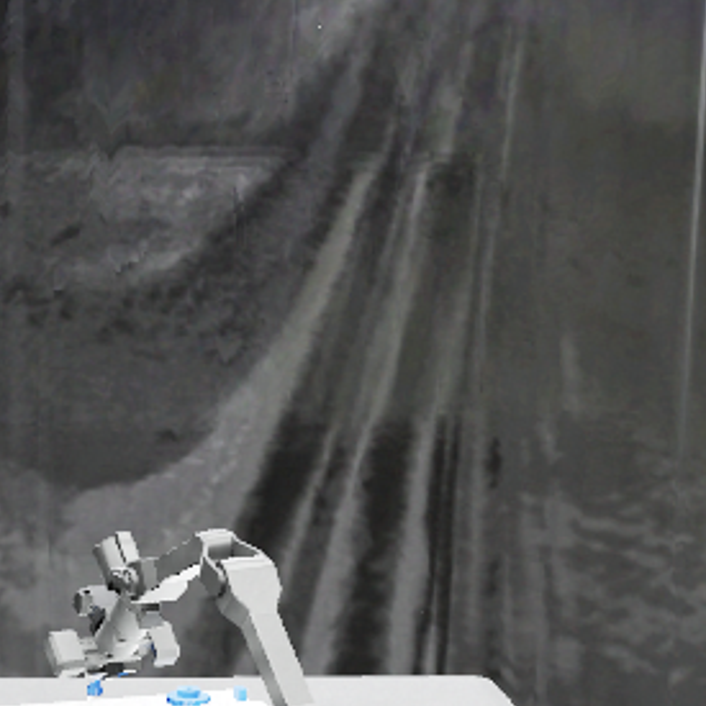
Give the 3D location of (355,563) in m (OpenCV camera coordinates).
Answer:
(0.005, 0.366, 5.172)

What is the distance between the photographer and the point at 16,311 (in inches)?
194.40

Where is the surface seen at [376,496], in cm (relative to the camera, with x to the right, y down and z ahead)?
(4.0, 24.9, 515.9)

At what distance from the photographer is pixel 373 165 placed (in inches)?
203.13

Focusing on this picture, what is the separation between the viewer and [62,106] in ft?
16.293

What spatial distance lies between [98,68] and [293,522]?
2.764ft

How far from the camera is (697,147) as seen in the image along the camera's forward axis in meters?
5.148

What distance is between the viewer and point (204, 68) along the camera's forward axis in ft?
16.752

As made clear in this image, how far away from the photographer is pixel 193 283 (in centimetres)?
510.5

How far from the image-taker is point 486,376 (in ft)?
17.024

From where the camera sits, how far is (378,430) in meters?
5.154

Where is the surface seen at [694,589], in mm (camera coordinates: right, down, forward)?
(598, 413, 5223)

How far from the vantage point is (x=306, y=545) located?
5153 mm

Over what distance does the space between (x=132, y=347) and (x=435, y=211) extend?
57.9 centimetres
